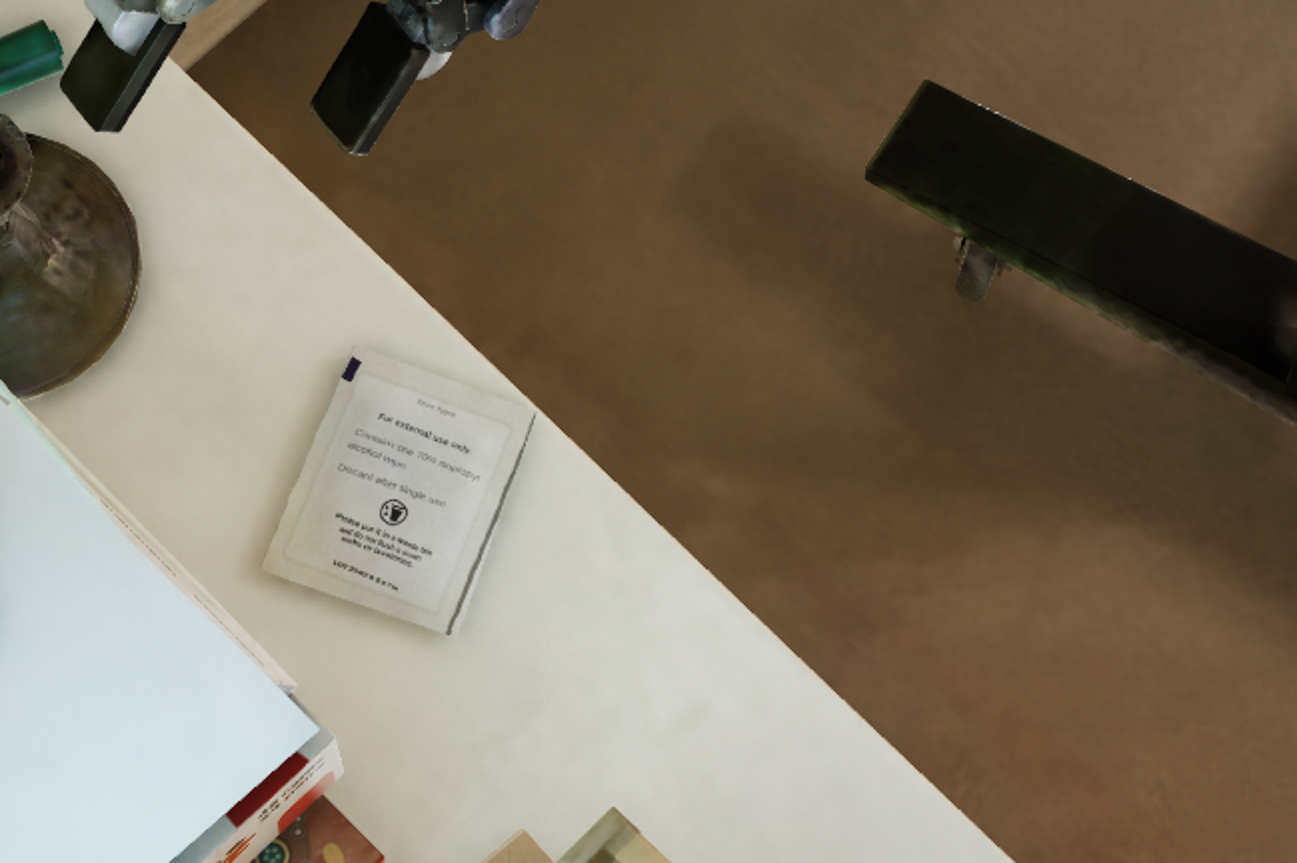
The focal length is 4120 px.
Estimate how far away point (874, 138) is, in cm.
252.5
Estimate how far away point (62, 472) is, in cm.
120.2
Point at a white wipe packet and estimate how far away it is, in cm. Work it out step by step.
Position in the image: (370, 484)
Edges: (358, 602), (440, 375)
Size in pixels = sqrt((440 - 358)^2 + (602 - 375)^2) = 241 px
Physical size ≈ 8.1 cm
Distance from the camera = focal length * physical size / size in pixels = 4120 * 8.1 / 241 = 138.5 cm
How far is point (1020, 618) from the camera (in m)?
2.425
